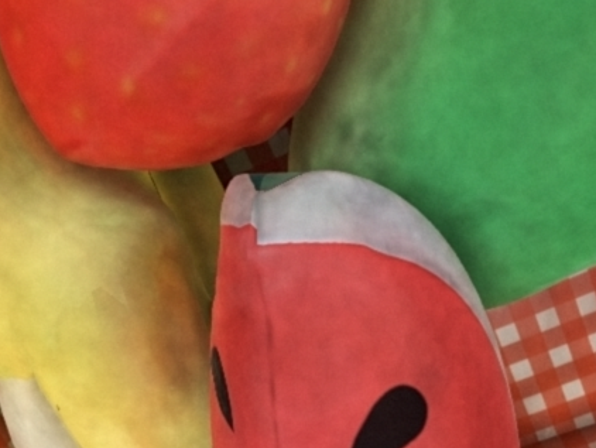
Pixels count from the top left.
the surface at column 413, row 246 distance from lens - 0.079 m
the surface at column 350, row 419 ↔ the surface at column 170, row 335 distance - 0.038 m
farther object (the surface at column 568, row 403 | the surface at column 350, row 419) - the surface at column 568, row 403
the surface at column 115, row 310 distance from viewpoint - 0.101 m
